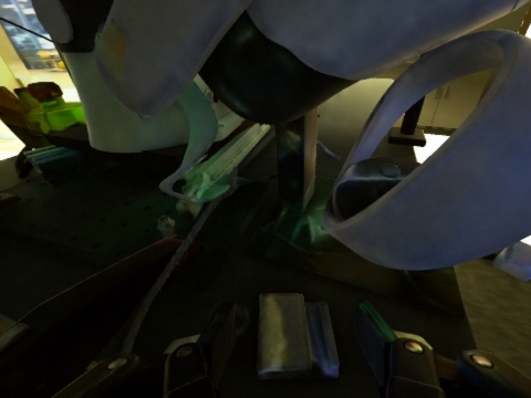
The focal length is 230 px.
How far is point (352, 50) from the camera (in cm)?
7.5
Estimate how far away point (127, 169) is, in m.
0.287
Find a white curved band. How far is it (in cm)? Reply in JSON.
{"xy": [378, 207], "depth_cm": 6.0}
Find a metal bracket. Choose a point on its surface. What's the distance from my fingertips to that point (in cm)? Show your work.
Where the fingertips would meet: at (295, 312), depth ≈ 12.6 cm
Metal bracket: at (288, 333), depth ≈ 12.3 cm
Ahead = object depth - fingertip depth = 12.3 - 12.6 = -0.3 cm
Right of the fingertips ≈ -0.4 cm
Down from the fingertips ≈ 1.0 cm
Total distance = √(ahead² + right² + down²) = √((-0.3)² + (-0.4)² + 1.0²) = 1.1 cm
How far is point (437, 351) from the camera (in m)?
0.127
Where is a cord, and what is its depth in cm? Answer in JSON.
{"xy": [128, 347], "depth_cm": 11.5}
